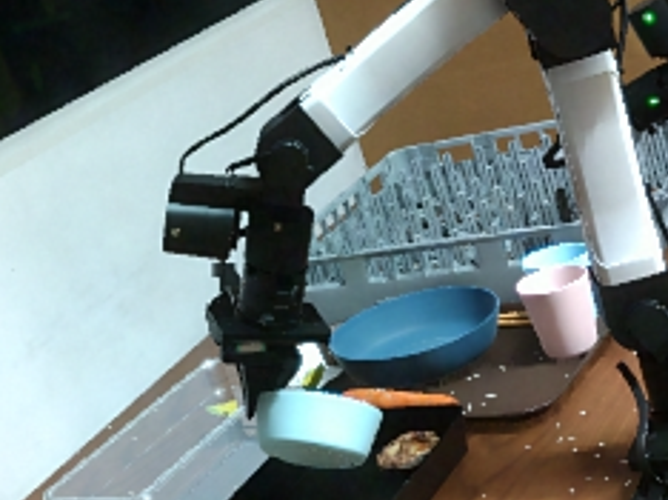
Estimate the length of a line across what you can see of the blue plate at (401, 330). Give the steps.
Actual span ≈ 18.9 cm
Edges: (334, 359), (499, 318)
Span in pixels = sqrt((499 - 334)^2 + (359 - 318)^2) = 170 px
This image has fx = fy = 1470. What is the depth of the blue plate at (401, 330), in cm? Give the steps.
Distance = focal length * actual span / span in pixels = 1470 * 18.9 / 170 = 163.4 cm
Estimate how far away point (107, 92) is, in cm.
203.0
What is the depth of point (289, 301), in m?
1.275
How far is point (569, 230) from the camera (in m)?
1.704
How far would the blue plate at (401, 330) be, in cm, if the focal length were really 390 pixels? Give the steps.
Distance = focal length * actual span / span in pixels = 390 * 18.9 / 170 = 43.4 cm
